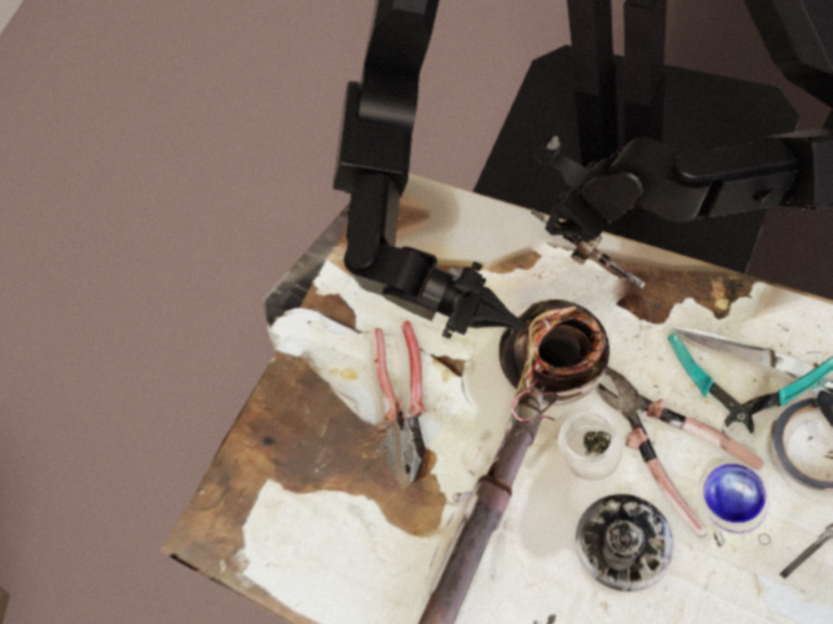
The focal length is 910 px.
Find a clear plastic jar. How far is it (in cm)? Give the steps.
Location: (580, 458)
Edges: (559, 446), (620, 446)
Apparent size = 620 - 559 = 61 px
True size: about 7.6 cm
Distance from the camera = focal length * true size / apparent size = 910 * 7.6 / 61 = 113.4 cm
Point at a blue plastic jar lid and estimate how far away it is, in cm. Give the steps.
Location: (738, 493)
Edges: (703, 493), (766, 493)
Apparent size = 766 - 703 = 63 px
True size: about 7.7 cm
Distance from the camera = focal length * true size / apparent size = 910 * 7.7 / 63 = 111.2 cm
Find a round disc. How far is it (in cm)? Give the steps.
Location: (611, 543)
Edges: (575, 542), (674, 542)
Apparent size = 674 - 575 = 99 px
True size: about 12.4 cm
Distance from the camera = focal length * true size / apparent size = 910 * 12.4 / 99 = 114.0 cm
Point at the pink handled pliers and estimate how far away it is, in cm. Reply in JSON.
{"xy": [628, 407], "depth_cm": 124.5}
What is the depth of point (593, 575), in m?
1.177
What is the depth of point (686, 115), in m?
2.008
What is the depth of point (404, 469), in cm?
129.8
